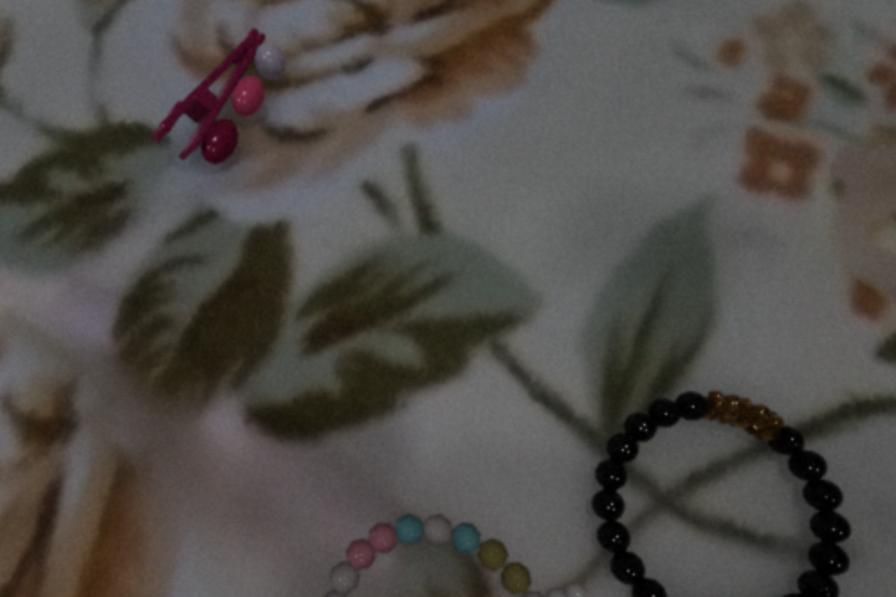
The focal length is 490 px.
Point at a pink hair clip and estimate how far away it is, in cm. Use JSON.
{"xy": [222, 137], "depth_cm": 14.9}
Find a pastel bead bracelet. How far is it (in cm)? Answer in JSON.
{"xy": [406, 532], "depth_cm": 12.0}
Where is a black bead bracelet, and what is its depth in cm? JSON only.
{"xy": [758, 415], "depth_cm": 12.6}
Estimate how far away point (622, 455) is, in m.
0.12
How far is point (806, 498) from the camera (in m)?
0.12
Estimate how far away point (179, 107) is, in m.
0.14
